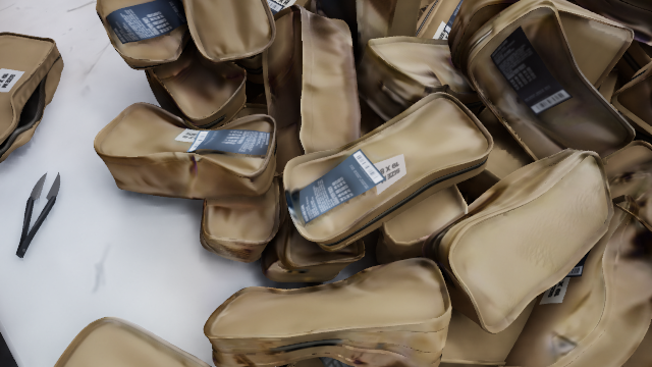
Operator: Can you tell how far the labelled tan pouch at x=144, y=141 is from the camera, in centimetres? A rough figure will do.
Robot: 42 centimeters
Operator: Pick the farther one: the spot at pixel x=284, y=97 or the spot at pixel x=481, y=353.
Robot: the spot at pixel x=284, y=97
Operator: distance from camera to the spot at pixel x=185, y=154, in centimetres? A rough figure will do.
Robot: 39 centimeters
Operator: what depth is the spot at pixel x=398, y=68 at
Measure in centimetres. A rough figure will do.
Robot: 39 centimeters
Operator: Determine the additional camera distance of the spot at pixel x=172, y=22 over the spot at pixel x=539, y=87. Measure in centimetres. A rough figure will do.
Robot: 6 centimeters
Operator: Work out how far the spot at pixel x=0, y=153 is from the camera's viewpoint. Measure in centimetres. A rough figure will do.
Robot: 43 centimeters
